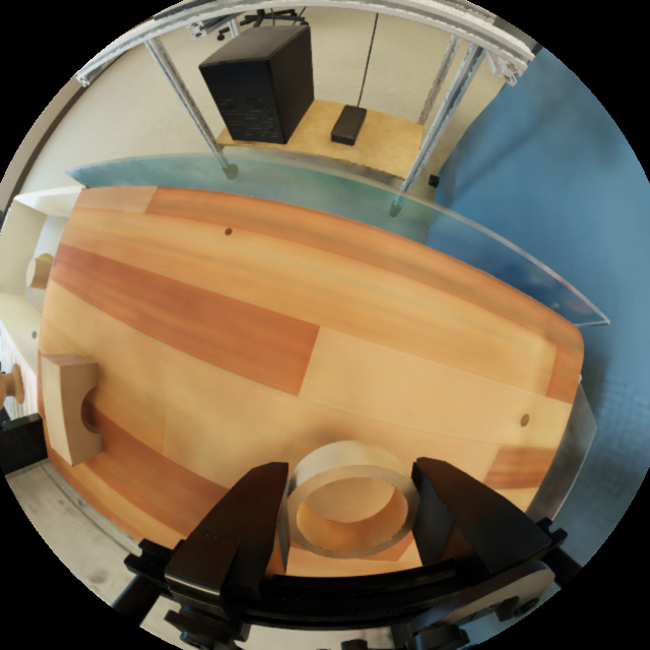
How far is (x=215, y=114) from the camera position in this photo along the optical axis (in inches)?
26.80

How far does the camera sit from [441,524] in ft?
0.127

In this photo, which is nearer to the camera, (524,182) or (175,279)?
(175,279)

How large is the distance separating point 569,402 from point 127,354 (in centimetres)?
26.2

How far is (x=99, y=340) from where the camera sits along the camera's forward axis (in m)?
0.099

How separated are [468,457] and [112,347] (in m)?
0.196

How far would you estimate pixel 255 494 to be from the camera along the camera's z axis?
50 mm

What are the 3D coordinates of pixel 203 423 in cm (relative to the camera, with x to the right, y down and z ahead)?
(-5.6, 4.5, 9.6)

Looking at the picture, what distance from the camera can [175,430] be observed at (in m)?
0.096

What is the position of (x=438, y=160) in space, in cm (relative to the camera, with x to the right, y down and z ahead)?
(39.9, -57.7, 66.0)

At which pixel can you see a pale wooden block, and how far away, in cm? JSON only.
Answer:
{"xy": [83, 445], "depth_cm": 7.8}

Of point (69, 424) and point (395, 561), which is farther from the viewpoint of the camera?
point (395, 561)

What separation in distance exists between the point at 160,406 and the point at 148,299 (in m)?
0.054

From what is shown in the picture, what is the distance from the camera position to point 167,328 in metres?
0.098

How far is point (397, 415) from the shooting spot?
0.315ft

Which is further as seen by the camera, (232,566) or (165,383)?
(165,383)

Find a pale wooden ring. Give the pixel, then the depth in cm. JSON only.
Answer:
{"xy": [368, 457], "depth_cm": 5.9}

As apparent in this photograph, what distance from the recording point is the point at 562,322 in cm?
9.7

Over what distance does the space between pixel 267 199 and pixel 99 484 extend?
0.223m
